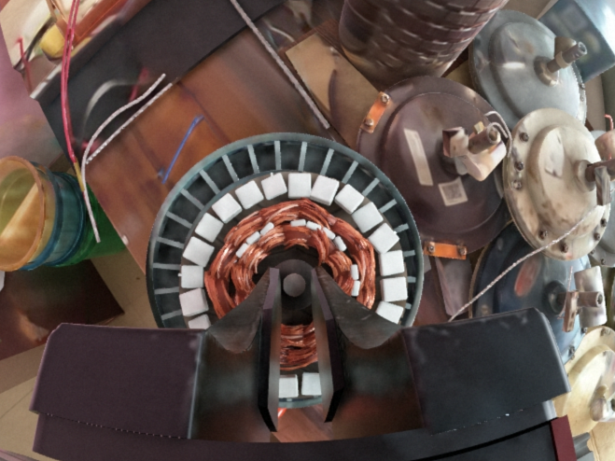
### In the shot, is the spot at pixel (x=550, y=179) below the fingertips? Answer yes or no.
No.

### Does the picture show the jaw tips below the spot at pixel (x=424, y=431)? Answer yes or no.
No.

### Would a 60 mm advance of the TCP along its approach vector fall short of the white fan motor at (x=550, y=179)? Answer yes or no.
Yes.

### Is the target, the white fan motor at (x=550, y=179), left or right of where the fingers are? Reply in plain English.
It's right for the white fan motor at (x=550, y=179).

